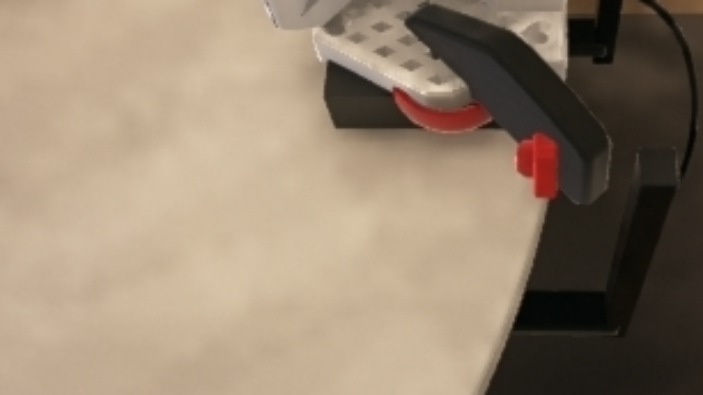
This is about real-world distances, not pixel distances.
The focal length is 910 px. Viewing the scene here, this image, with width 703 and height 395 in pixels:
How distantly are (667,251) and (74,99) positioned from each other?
0.386 meters

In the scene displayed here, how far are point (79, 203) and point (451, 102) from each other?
0.137 metres

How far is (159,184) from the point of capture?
337mm

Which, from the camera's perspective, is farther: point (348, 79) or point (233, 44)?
point (233, 44)

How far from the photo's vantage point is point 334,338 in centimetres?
30.2

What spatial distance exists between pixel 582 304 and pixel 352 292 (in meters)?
0.153

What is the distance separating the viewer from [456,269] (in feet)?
0.997

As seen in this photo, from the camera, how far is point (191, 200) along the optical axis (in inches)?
13.06

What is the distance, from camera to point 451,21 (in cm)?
28.4

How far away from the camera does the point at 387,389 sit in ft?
0.957

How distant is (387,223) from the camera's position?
315mm

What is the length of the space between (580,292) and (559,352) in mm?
158

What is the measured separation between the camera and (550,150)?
0.263 meters

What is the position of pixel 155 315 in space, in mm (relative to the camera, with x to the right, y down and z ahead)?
(-63, 39, 316)

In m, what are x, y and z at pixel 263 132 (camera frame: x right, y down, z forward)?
(-0.031, -0.024, 0.339)
